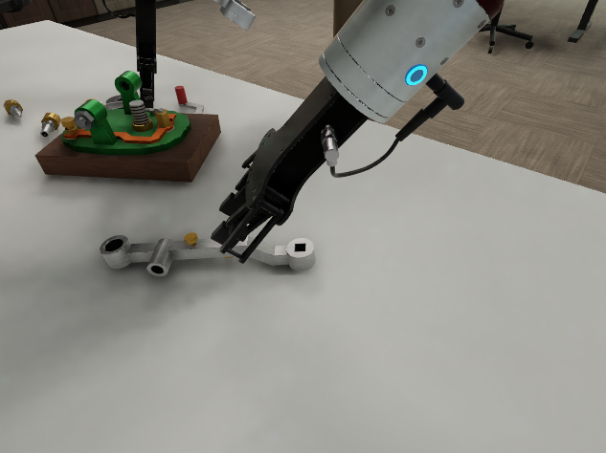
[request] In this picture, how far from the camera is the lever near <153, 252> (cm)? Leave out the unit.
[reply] 32
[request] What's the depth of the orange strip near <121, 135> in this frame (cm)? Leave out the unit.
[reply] 43
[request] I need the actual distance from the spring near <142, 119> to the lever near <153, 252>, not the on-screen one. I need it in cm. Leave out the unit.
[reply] 20
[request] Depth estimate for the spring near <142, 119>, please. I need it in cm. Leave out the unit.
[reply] 44
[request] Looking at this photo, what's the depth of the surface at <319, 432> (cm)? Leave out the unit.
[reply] 23
